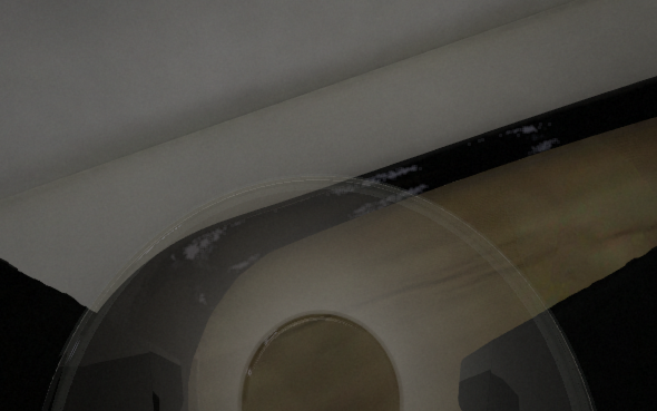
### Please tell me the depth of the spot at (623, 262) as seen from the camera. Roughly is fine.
Around 19 centimetres

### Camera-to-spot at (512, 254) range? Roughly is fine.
Around 20 centimetres

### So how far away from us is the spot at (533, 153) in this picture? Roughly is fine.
Around 22 centimetres

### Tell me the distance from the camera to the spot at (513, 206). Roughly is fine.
Around 21 centimetres

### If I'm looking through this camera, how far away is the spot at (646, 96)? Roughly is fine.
Around 23 centimetres

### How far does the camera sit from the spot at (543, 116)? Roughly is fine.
Around 21 centimetres

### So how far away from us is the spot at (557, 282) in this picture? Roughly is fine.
Around 19 centimetres

